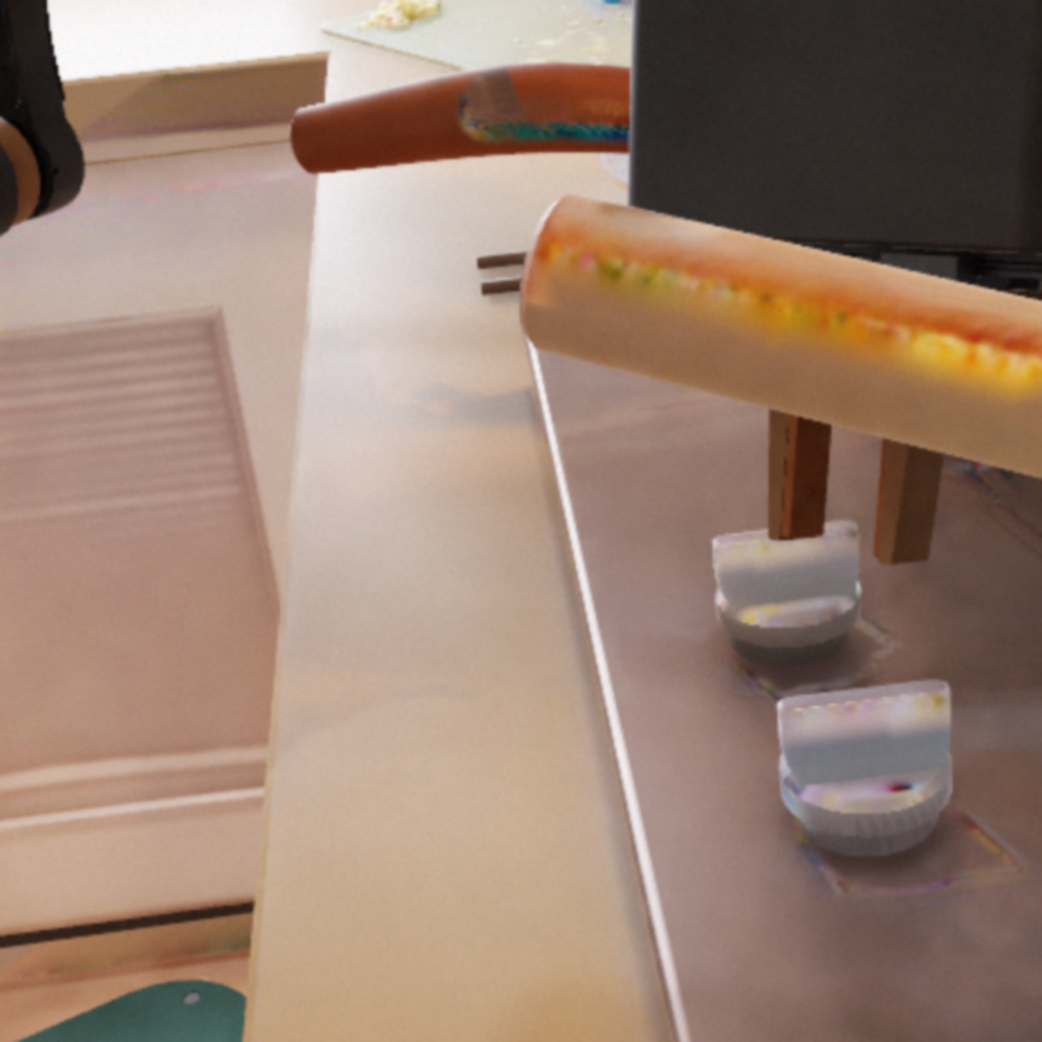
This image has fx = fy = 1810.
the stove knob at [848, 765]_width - 4.2 centimetres.
